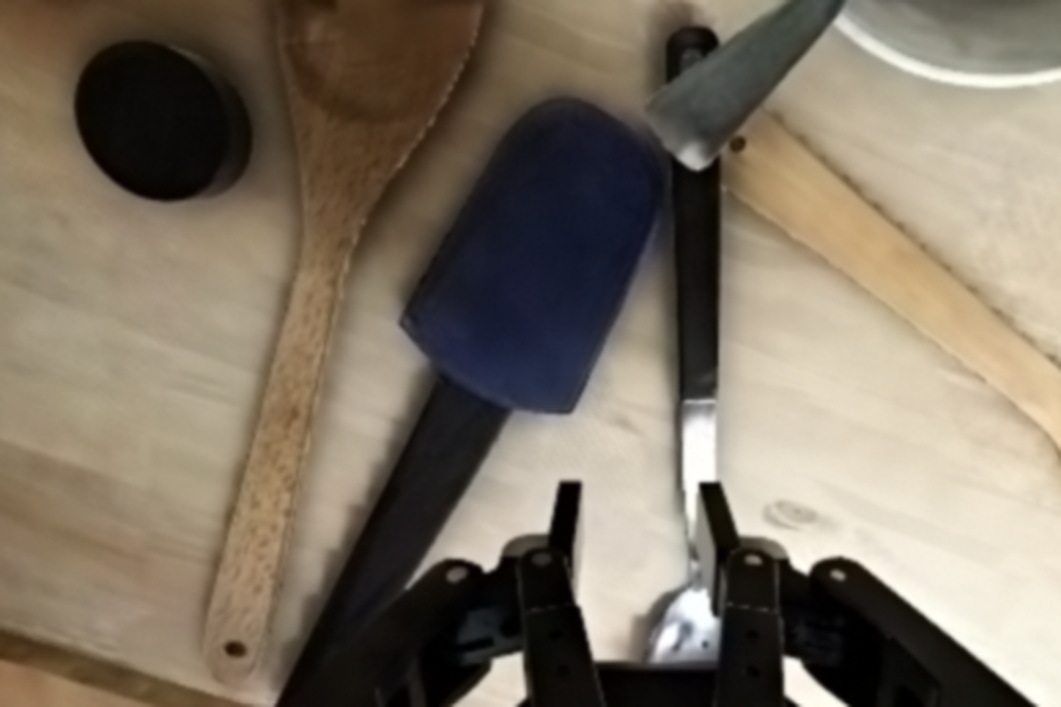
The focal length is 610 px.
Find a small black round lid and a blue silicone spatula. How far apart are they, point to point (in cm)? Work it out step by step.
Small black round lid: pixel (198, 127), depth ≈ 20.1 cm
Blue silicone spatula: pixel (503, 272), depth ≈ 22.0 cm
Offset across the image ≈ 10.7 cm
Depth offset = 22.0 − 20.1 = 1.9 cm
Total distance = √(offset across the image² + depth offset²) = √(10.7² + 1.9²) = 10.9 cm
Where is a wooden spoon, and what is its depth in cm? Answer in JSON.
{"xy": [415, 23], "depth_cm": 20.0}
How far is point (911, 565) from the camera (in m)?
0.262
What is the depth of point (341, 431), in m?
0.246
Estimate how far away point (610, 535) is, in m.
0.258
